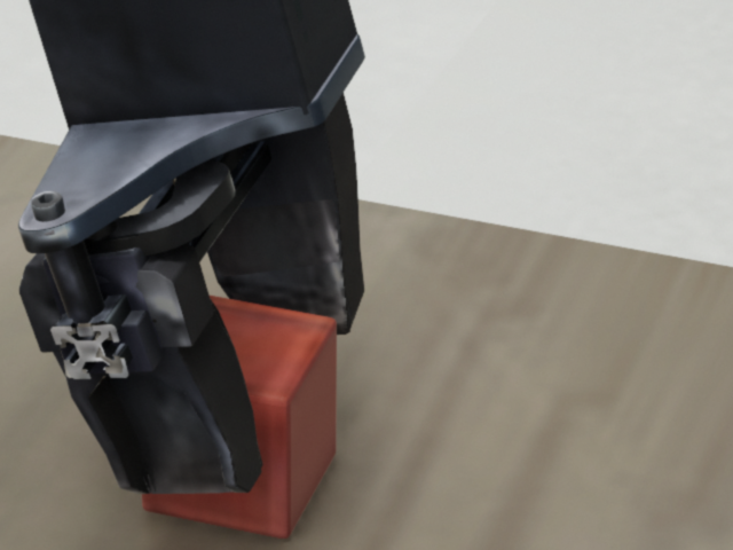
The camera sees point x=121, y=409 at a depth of 0.53 metres.
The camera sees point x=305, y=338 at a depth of 0.56 metres.
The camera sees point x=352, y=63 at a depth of 0.52 metres.
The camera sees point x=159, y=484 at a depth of 0.54 metres.
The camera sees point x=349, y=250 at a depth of 0.57 metres.
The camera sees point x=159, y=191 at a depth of 0.54 metres.
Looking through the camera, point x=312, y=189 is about 0.56 metres away.
